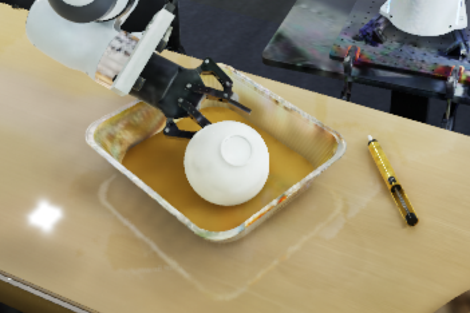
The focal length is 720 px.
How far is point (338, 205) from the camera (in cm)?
105.1
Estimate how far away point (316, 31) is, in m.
1.568
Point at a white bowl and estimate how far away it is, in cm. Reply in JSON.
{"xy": [216, 167], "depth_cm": 99.2}
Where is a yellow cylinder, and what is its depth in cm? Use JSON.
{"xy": [379, 157], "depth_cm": 111.0}
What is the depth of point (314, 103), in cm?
124.2
